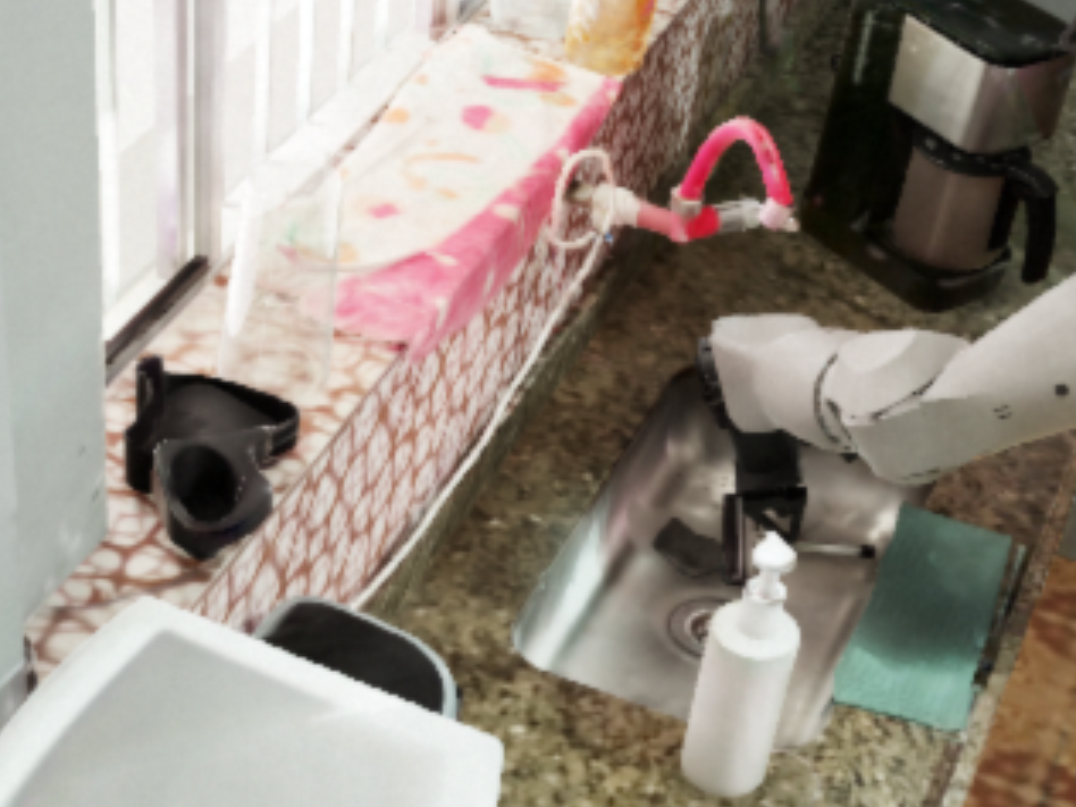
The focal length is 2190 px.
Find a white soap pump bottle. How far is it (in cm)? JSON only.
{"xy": [754, 631], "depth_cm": 177.8}
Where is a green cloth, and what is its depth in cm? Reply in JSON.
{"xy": [904, 628], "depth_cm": 206.7}
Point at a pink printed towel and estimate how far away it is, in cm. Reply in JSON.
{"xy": [488, 158], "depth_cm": 206.9}
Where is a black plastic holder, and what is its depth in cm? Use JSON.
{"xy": [216, 457], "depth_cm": 164.8}
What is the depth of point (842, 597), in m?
2.29
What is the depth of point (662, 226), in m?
2.14
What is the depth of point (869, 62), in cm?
242.6
